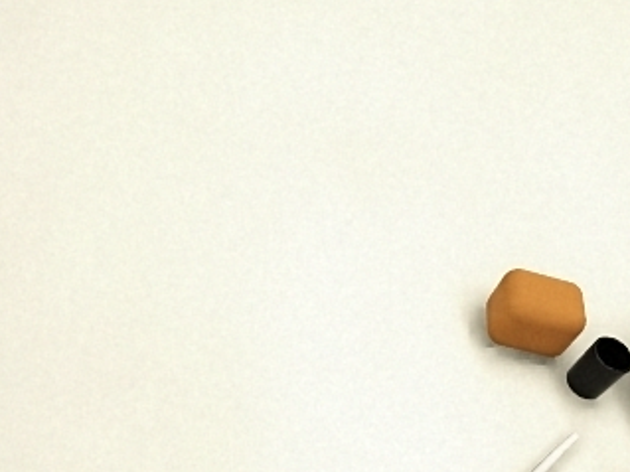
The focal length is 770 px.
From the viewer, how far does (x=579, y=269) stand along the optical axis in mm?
600

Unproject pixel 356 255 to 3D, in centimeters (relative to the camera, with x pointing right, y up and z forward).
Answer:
(3.0, -1.5, 55.0)

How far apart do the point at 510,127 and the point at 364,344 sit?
1.000 ft

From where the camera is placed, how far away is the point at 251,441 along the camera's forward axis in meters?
0.43

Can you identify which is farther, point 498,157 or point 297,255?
point 498,157

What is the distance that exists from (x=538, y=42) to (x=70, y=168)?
1.684ft

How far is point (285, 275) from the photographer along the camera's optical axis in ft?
1.71

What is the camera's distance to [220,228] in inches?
21.09

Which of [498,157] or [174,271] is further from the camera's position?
[498,157]

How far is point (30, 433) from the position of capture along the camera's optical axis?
406 millimetres

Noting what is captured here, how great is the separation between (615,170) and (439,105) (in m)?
0.17

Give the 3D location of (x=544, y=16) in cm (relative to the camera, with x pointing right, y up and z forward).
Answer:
(25.3, 23.8, 86.0)

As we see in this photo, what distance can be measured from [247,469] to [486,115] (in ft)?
1.38

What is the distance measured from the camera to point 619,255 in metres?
0.62

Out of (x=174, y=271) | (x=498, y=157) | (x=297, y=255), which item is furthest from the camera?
(x=498, y=157)

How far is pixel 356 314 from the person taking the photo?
0.51 m

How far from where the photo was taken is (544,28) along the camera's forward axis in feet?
2.76
